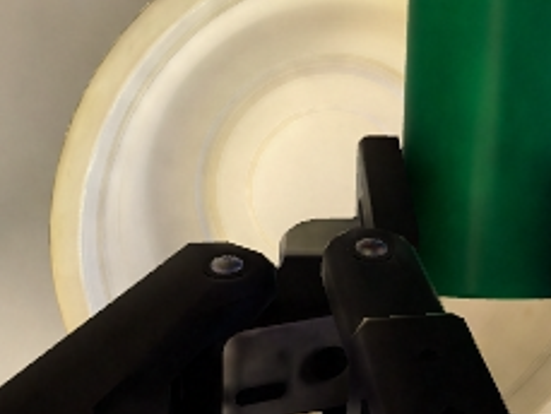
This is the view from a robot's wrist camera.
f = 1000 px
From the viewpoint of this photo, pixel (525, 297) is 15.5 centimetres away.
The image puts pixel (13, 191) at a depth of 28.9 centimetres.
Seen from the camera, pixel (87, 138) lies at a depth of 22.9 centimetres.
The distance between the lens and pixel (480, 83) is 15.5 centimetres.
